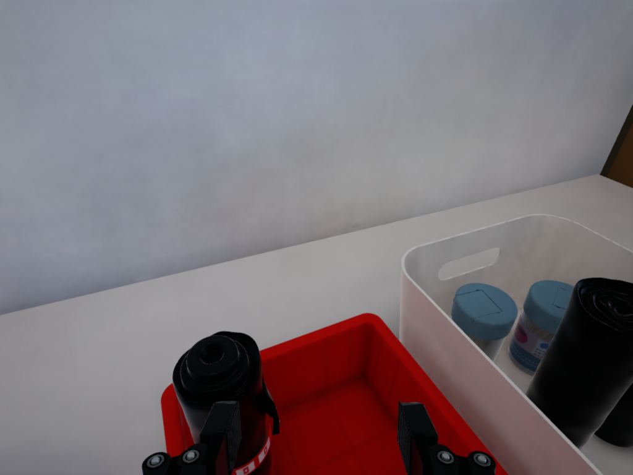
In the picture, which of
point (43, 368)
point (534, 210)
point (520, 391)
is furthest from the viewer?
point (534, 210)

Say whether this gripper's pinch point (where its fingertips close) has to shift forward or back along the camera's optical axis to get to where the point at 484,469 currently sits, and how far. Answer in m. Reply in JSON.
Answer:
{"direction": "back", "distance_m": 0.034}

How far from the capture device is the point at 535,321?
309mm

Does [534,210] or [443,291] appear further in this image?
[534,210]

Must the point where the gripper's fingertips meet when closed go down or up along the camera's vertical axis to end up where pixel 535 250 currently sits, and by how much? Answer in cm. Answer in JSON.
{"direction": "up", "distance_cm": 5.3}

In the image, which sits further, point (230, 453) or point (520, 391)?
point (520, 391)

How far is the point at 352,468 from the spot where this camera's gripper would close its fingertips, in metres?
0.172

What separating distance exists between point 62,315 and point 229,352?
34.1cm

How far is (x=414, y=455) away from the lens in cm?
11.5

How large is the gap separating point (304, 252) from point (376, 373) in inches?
8.84

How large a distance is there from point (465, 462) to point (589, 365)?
13.9 centimetres

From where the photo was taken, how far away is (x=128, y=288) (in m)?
0.444

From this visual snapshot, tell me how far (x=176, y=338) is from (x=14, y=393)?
0.141m

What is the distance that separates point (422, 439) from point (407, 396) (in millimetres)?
170

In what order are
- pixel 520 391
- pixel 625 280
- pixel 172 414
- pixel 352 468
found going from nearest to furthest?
pixel 520 391, pixel 172 414, pixel 352 468, pixel 625 280

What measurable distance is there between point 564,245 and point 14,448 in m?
0.515

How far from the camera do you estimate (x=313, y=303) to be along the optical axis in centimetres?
42.1

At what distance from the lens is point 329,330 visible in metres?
0.294

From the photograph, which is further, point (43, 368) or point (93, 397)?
point (43, 368)

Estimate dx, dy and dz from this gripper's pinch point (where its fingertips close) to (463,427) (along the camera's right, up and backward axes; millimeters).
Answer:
(91, -51, -91)

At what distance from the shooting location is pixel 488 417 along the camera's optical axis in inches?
9.45

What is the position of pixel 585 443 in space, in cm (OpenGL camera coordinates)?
(17.4, -13.4, -23.8)

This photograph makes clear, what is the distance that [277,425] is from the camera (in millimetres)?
174

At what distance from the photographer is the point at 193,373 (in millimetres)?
162

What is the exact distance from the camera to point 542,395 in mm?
234

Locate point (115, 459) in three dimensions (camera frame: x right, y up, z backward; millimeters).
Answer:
(-155, -171, -283)

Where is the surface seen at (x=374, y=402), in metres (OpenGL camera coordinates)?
(0.050, -0.142, -0.315)
